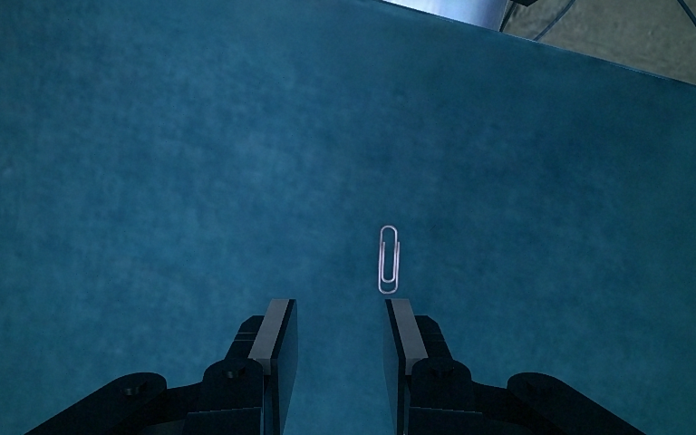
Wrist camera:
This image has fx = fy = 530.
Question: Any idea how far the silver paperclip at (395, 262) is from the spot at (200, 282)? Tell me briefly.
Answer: Going straight from the silver paperclip at (395, 262) to the spot at (200, 282) covers 3.1 in.

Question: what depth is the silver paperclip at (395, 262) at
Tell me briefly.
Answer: The z-distance from the camera to the silver paperclip at (395, 262) is 8.3 in.

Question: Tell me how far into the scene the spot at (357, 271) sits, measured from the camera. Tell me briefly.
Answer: The distance from the camera to the spot at (357, 271) is 8.4 in.

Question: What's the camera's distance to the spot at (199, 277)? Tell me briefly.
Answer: The z-distance from the camera to the spot at (199, 277) is 8.4 in.

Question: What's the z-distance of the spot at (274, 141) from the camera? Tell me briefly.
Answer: The spot at (274, 141) has a depth from the camera of 8.0 in.

